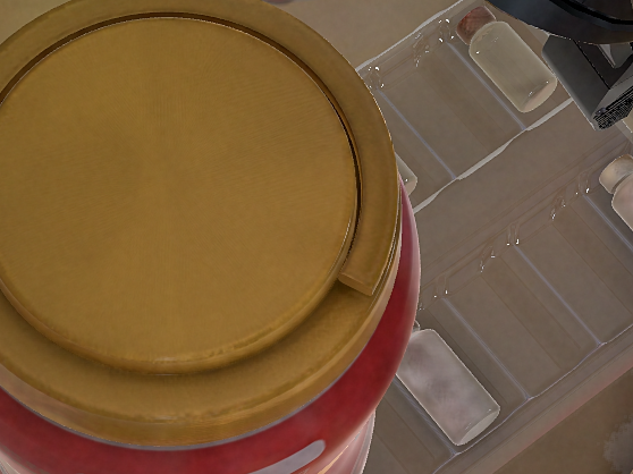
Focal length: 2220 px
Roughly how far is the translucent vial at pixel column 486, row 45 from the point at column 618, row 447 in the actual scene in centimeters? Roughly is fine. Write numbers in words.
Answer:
sixteen centimetres
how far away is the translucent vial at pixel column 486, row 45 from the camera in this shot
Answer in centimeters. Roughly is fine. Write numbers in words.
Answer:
eighty-two centimetres
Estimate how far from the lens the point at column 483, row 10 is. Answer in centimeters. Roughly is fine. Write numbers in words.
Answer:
eighty-three centimetres
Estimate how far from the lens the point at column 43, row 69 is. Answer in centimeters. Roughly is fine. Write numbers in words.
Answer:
fifty-nine centimetres
